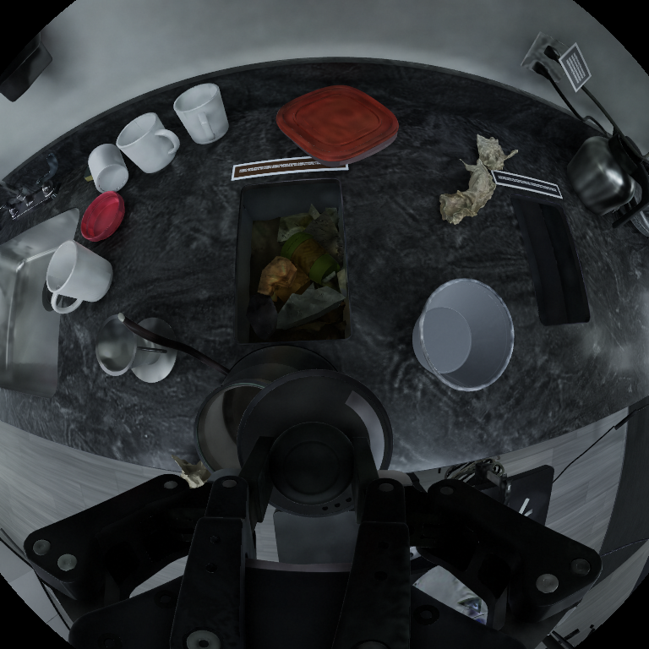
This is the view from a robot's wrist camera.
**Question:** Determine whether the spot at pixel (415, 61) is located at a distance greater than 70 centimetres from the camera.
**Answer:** no

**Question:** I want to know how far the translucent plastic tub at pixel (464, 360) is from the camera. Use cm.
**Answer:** 33.3

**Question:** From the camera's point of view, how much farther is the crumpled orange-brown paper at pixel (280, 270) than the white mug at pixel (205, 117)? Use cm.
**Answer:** 21.7

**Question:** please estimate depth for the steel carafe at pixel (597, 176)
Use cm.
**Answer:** 30.2

